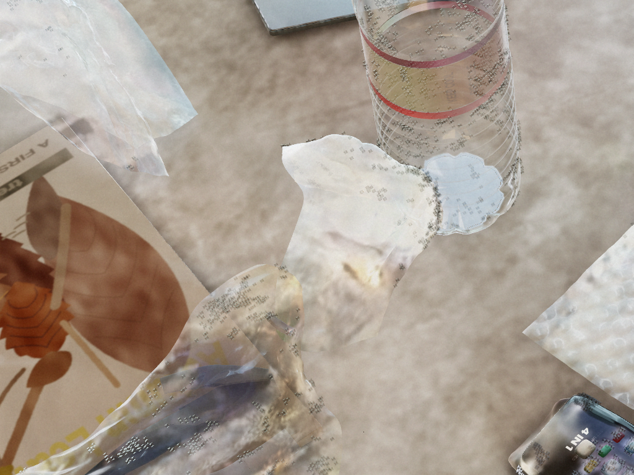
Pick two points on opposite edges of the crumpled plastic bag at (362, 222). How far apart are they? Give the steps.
Physical span: about 9.2 cm
Edge pixels: (362, 142), (363, 340)
Apparent span = sqrt((363 - 362)^2 + (340 - 142)^2) = 198 px
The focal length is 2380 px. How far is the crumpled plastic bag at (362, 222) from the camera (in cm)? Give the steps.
Depth = focal length * physical span / apparent span = 2380 * 9.2 / 198 = 110.6 cm
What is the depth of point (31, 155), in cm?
116.1
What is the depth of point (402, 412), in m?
1.058
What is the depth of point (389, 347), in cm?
107.9
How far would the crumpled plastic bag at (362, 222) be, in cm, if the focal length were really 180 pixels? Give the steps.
Depth = focal length * physical span / apparent span = 180 * 9.2 / 198 = 8.4 cm
